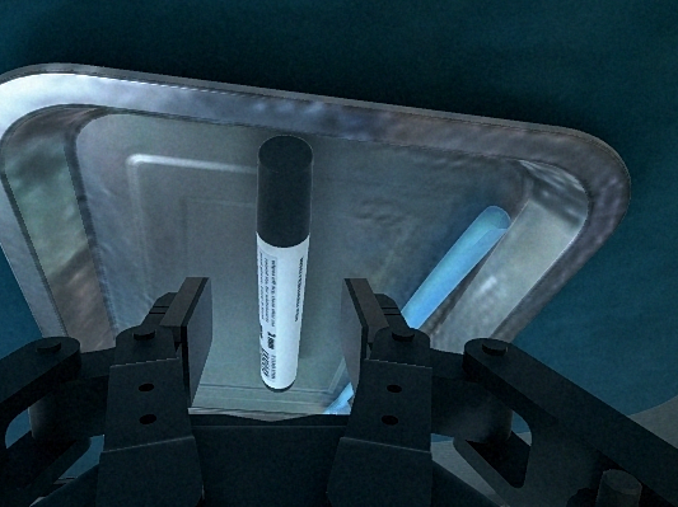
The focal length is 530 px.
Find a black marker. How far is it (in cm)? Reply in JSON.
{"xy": [285, 271], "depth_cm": 17.4}
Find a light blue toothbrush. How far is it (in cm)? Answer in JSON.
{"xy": [462, 256], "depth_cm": 18.0}
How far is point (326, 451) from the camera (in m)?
0.081
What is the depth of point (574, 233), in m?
0.162
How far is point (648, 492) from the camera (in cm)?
7.3
